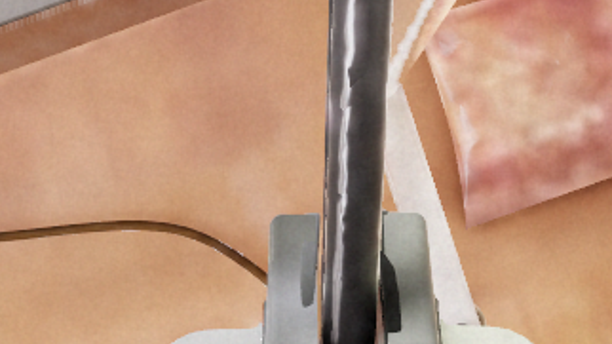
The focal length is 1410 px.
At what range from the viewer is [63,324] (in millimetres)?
923

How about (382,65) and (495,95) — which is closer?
(382,65)

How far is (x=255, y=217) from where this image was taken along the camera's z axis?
3.023 feet

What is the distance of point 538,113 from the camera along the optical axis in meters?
0.877

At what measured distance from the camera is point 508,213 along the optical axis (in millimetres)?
904

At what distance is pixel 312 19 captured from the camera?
922 millimetres

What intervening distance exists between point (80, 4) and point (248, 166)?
1.456 ft

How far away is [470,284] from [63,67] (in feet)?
0.989

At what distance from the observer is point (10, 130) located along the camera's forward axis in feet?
3.033

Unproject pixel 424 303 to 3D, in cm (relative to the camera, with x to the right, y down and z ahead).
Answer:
(1.5, 1.7, 17.7)

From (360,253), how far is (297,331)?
0.013 meters

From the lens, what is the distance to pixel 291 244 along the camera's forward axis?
7.52 inches

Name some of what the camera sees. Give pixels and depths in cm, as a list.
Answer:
- reddish square (519,111): 87.7 cm

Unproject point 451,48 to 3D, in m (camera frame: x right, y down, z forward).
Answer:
(0.091, -0.077, 0.879)

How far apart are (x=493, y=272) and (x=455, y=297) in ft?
0.441

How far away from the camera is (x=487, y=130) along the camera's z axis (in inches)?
34.69
